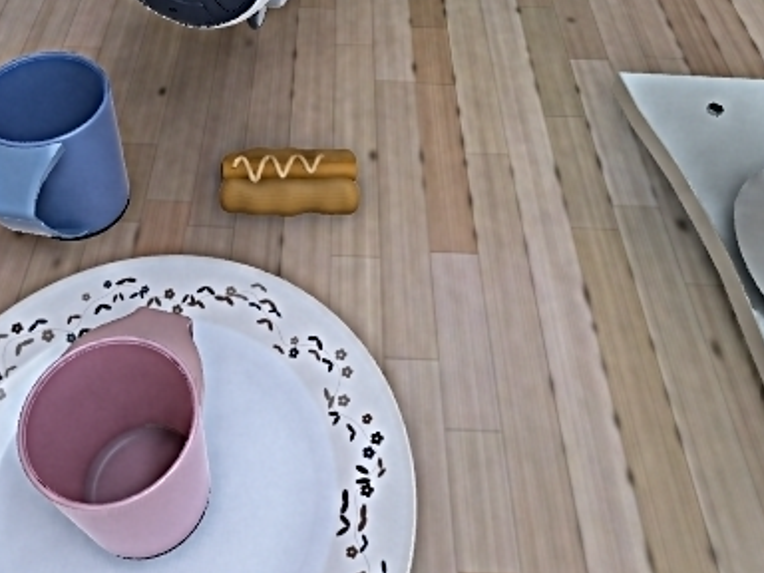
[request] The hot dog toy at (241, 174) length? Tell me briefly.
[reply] Judging from the image, the hot dog toy at (241, 174) is about 9.1 cm long.
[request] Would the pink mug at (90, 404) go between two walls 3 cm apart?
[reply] No
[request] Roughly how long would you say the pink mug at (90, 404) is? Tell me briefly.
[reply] The longest visible dimension of the pink mug at (90, 404) is 11.1 cm.
